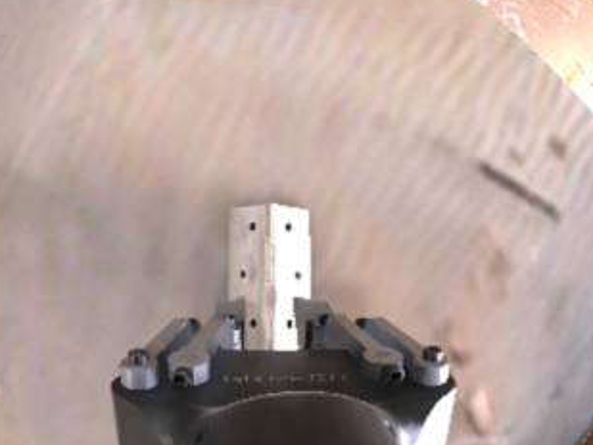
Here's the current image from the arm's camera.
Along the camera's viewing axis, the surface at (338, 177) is 275 millimeters out.
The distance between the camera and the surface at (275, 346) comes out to 233 millimeters.
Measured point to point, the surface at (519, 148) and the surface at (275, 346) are 201 millimeters apart.
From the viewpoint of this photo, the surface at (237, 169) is 269 millimeters away.
